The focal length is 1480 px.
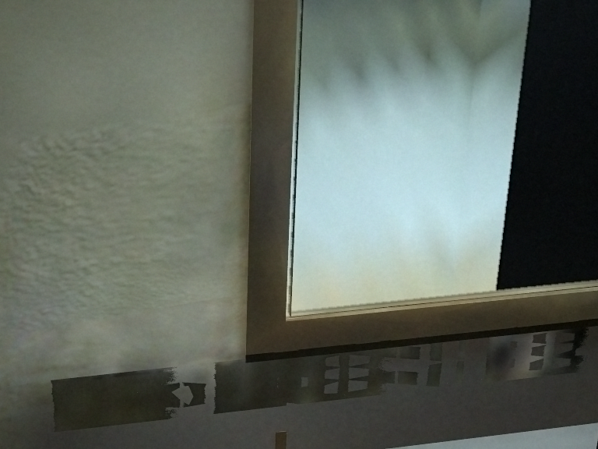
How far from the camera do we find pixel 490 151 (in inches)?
74.14

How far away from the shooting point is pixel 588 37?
1.839 meters

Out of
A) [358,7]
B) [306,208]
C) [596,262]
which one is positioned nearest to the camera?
[358,7]

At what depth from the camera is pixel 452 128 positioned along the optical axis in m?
1.853

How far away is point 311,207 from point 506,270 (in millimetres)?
300

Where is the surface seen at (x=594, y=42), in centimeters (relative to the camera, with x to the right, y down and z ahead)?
(36.9, -22.7, 184.5)

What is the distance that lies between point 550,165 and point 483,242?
13.4 centimetres

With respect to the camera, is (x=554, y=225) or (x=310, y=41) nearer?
(x=310, y=41)

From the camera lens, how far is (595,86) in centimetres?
187.6

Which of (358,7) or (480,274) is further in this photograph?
(480,274)

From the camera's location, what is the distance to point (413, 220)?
190.4 cm

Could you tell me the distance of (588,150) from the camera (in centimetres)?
192.0

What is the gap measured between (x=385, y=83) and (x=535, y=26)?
0.650 feet

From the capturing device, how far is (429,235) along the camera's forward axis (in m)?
1.921

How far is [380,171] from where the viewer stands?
185.7 centimetres

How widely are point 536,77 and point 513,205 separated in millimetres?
180

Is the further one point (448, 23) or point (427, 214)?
point (427, 214)

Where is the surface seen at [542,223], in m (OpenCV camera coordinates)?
(0.322, -0.002, 1.956)

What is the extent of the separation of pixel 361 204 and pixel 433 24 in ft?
0.819

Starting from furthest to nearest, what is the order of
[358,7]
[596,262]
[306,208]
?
1. [596,262]
2. [306,208]
3. [358,7]

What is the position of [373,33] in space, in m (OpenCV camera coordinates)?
(0.089, -0.228, 1.764)

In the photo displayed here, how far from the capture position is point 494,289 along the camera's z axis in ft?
6.525

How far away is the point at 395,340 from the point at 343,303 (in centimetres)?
9.7
